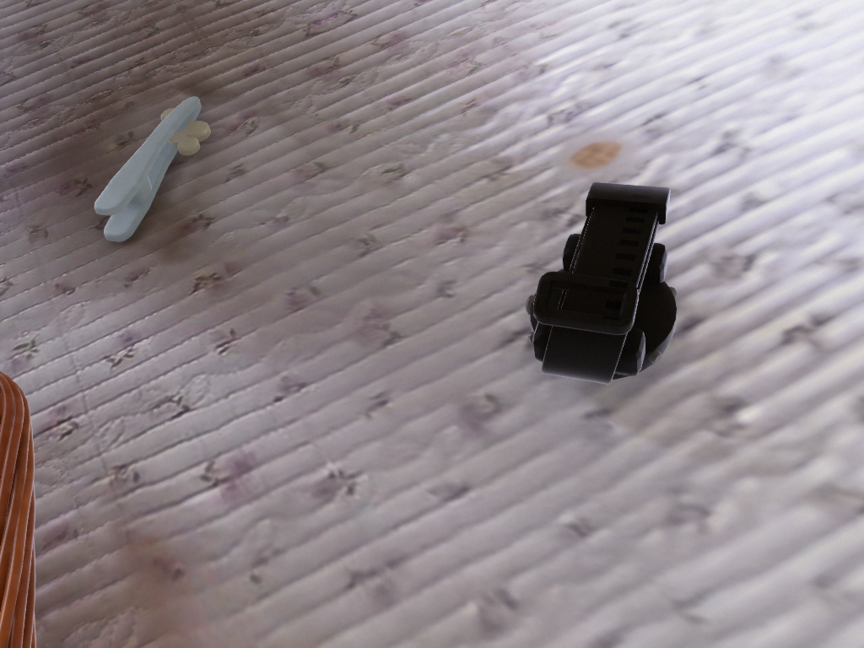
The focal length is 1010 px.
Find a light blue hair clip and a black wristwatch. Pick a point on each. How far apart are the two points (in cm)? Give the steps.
Light blue hair clip: pixel (128, 206), depth ≈ 44.2 cm
Black wristwatch: pixel (586, 306), depth ≈ 30.3 cm
Gap in the image plane ≈ 18.4 cm
Depth gap = 44.2 − 30.3 = 13.9 cm
Total distance = √(gap in the image plane² + depth gap²) = √(18.4² + 13.9²) = 23.1 cm
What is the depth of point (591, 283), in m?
0.302
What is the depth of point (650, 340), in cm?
33.6
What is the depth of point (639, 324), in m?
0.340
